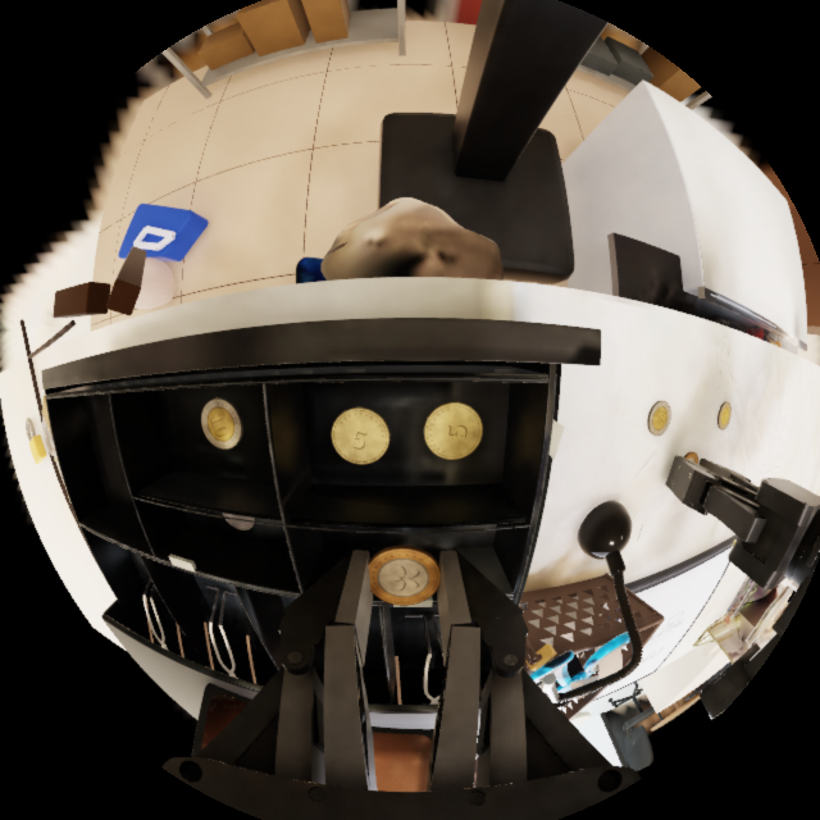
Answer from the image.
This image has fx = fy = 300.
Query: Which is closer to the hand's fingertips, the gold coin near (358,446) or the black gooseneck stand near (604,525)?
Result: The gold coin.
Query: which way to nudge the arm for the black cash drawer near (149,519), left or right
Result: Left.
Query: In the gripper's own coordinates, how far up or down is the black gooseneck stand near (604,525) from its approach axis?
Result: 24 millimetres down.
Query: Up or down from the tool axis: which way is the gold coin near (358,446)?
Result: Up.
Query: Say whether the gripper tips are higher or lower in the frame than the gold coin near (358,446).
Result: Lower.
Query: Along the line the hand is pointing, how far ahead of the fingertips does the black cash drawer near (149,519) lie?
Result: Roughly 7 millimetres.
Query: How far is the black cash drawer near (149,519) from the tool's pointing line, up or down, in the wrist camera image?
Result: 5 millimetres up.
